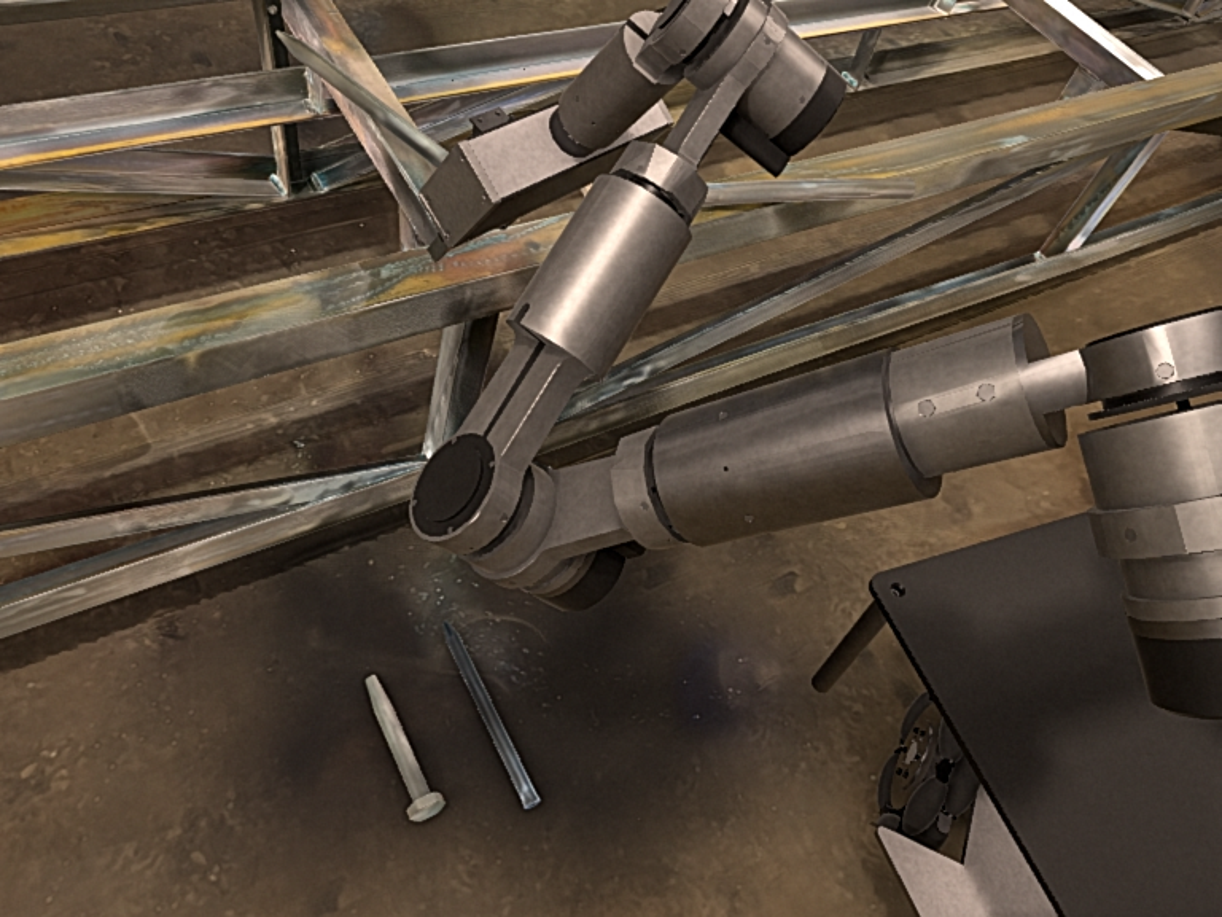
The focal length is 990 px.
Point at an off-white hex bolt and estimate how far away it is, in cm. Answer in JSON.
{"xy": [419, 809], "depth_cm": 92.1}
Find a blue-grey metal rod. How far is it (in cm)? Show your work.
Position in the image: (498, 728)
Edges: (445, 621), (533, 806)
Apparent size = sqrt((533 - 445)**2 + (806 - 621)**2) = 205 px
True size ~ 21.6 cm
Depth = focal length * true size / apparent size = 990 * 21.6 / 205 = 104.3 cm
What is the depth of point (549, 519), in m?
0.513
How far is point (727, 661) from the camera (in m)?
1.100
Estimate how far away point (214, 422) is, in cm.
117.4
